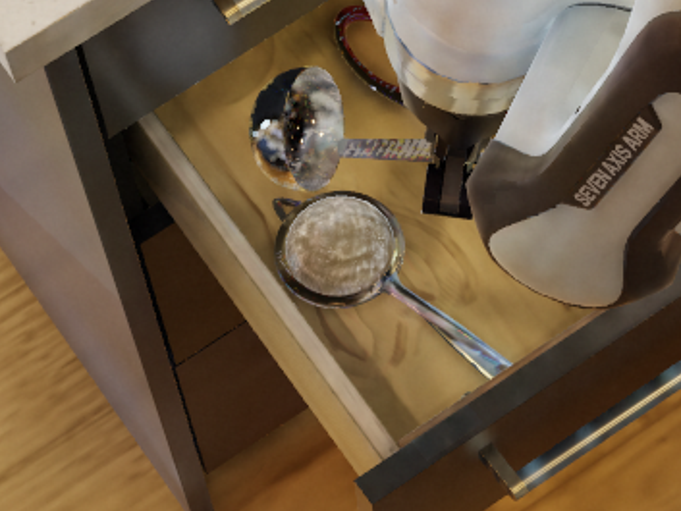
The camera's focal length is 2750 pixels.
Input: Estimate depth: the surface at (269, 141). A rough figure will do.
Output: 1.5 m
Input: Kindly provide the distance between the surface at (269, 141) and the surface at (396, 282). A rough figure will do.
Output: 0.2 m
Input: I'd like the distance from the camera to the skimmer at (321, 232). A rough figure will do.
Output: 1.6 m
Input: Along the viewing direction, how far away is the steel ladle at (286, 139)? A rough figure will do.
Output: 1.5 m
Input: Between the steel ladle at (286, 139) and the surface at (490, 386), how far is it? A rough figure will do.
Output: 0.2 m
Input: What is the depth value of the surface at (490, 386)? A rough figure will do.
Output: 1.5 m
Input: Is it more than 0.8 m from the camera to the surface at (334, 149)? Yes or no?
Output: yes
